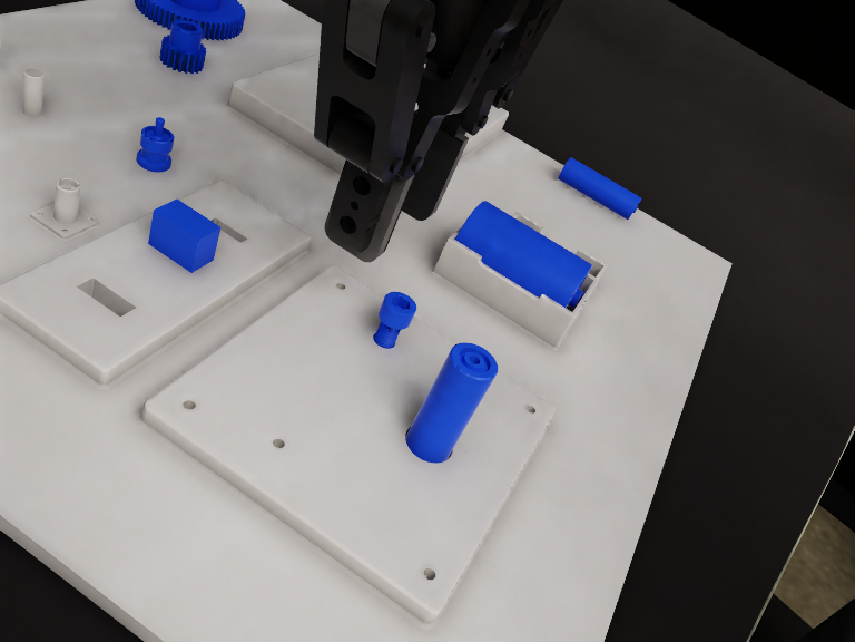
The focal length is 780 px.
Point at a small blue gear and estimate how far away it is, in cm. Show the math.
Position in the image: (188, 38)
Edge pixels: (179, 72), (188, 20)
Size in the image = sqrt((188 - 179)^2 + (72 - 20)^2) = 53 px
Actual size ≈ 2.8 cm
Distance = focal length * actual size / size in the image = 780 * 2.8 / 53 = 41.2 cm
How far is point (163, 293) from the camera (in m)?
0.28
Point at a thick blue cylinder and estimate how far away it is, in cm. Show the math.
Position in the image: (519, 247)
Edge pixels: (465, 220), (582, 291)
Size in the image = sqrt((582 - 465)^2 + (291 - 220)^2) = 137 px
Actual size ≈ 6.2 cm
Distance = focal length * actual size / size in the image = 780 * 6.2 / 137 = 35.3 cm
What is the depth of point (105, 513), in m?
0.22
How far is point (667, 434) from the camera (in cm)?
33.2
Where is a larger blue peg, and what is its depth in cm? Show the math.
Position in the image: (477, 372)
Edge pixels: (429, 391), (473, 415)
Size in the image = sqrt((473 - 429)^2 + (415 - 391)^2) = 50 px
Actual size ≈ 1.6 cm
Distance = focal length * actual size / size in the image = 780 * 1.6 / 50 = 25.0 cm
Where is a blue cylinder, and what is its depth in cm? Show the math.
Position in the image: (618, 205)
Edge pixels: (563, 167), (636, 210)
Size in the image = sqrt((636 - 563)^2 + (210 - 167)^2) = 85 px
Actual size ≈ 5.0 cm
Distance = focal length * actual size / size in the image = 780 * 5.0 / 85 = 45.9 cm
